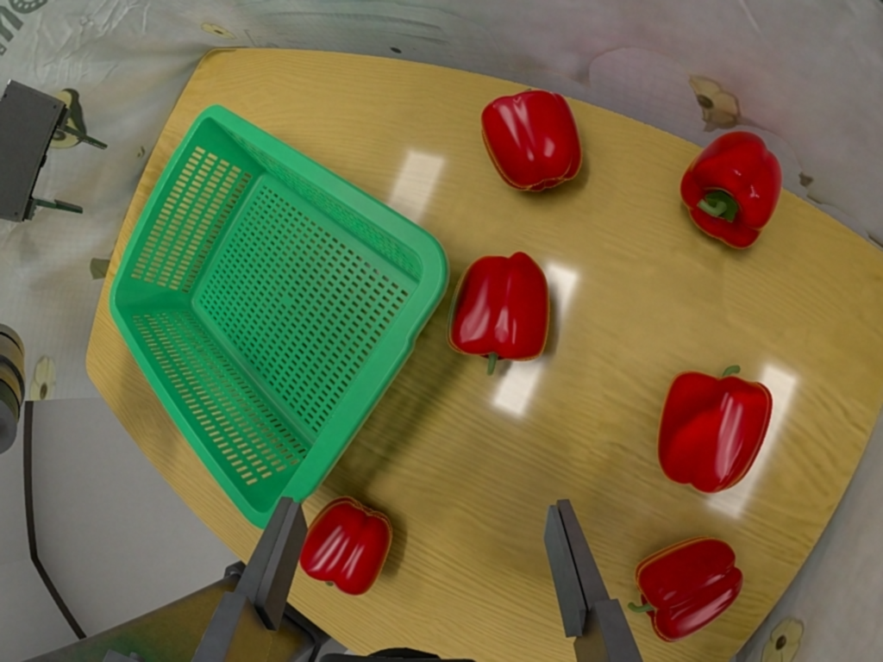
the green plastic basket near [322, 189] or the red pepper near [509, 325] closer to fingers
A: the green plastic basket
B: the red pepper
Answer: B: the red pepper
my fingertips and the point at [728, 317], less than 5 inches apart?
A: No
B: Yes
Answer: A: No
How far to the left or right of where the gripper is pointing is the point at [635, 244]?
A: left 6 inches
B: right 6 inches
Answer: B: right 6 inches
On which side, left or right, of the fingers is the point at [475, 362]?
A: left
B: right
Answer: B: right
The point at [635, 244]: how far above or below the gripper axis, as the wrist camera sees it?
A: down 2 inches
B: up 2 inches
Answer: B: up 2 inches
